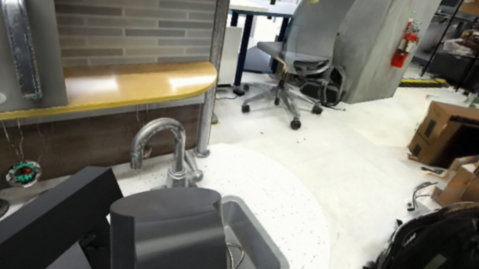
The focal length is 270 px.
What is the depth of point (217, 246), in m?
0.11
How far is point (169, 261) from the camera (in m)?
0.10
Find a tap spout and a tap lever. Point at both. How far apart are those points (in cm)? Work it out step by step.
Tap spout: pixel (135, 158), depth ≈ 42.0 cm
Tap lever: pixel (189, 157), depth ≈ 56.9 cm
Offset across the image ≈ 6.7 cm
Depth offset = 56.9 - 42.0 = 14.9 cm
Distance = √(offset across the image² + depth offset²) = √(6.7² + 14.9²) = 16.3 cm
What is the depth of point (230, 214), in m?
0.57
